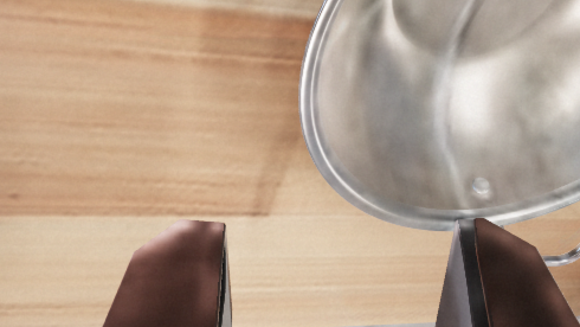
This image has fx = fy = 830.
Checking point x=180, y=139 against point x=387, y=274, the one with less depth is point x=180, y=139.
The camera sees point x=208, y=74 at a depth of 17.5 centimeters.
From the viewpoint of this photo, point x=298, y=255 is 22.5 centimeters away.
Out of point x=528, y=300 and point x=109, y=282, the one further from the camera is point x=109, y=282.
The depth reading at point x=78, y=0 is 15.6 centimeters.
